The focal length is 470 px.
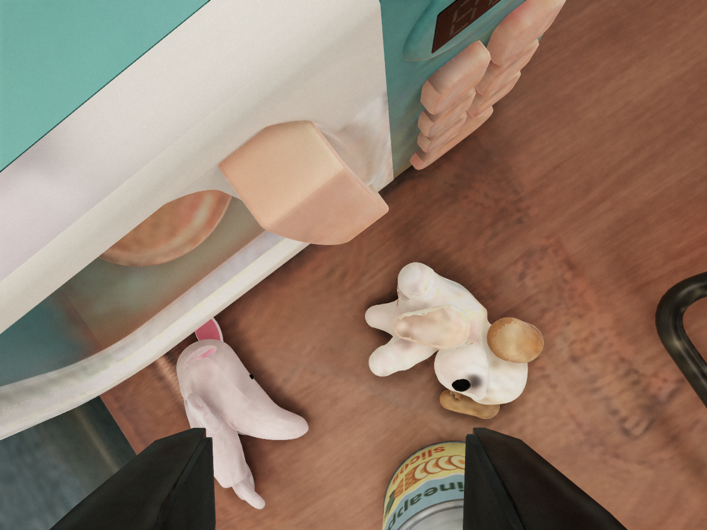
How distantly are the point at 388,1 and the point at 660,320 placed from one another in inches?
5.78

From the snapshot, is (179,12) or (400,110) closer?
(179,12)

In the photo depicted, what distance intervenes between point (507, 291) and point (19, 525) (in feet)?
0.78

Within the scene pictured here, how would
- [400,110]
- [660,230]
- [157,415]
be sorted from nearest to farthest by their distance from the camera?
[400,110] < [660,230] < [157,415]

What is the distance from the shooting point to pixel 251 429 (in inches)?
7.78

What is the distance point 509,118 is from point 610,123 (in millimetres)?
41

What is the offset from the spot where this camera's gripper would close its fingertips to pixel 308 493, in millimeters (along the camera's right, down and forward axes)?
(-17, 59, 113)

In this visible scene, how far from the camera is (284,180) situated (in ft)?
0.28

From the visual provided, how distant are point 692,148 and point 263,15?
20.4cm

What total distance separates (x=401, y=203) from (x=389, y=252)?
2.2cm

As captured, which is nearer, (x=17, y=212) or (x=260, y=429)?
(x=17, y=212)

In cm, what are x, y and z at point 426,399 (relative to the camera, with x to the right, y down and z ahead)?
(3.2, 6.0, 20.7)

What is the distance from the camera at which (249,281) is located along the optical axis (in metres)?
0.19

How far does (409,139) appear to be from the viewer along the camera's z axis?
152 millimetres

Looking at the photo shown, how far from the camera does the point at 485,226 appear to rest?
0.669 ft

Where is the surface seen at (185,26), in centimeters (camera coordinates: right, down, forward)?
(-2.2, -3.1, 6.1)

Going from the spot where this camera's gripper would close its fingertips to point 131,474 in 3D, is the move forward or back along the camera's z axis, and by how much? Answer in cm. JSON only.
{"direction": "back", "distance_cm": 2.0}

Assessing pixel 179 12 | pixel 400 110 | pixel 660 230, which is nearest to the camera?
pixel 179 12

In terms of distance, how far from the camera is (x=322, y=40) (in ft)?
0.21

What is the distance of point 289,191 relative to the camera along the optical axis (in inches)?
3.37

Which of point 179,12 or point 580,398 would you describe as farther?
point 580,398

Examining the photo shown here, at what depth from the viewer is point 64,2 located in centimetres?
6.3

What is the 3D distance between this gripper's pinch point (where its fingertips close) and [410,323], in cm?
8.2

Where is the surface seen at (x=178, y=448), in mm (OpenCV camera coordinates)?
(-34, 35, 90)

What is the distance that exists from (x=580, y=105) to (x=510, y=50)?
10.5cm

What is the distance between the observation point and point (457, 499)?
15.5cm

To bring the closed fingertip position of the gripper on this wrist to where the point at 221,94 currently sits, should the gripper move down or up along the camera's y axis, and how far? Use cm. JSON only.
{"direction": "up", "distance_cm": 6.8}
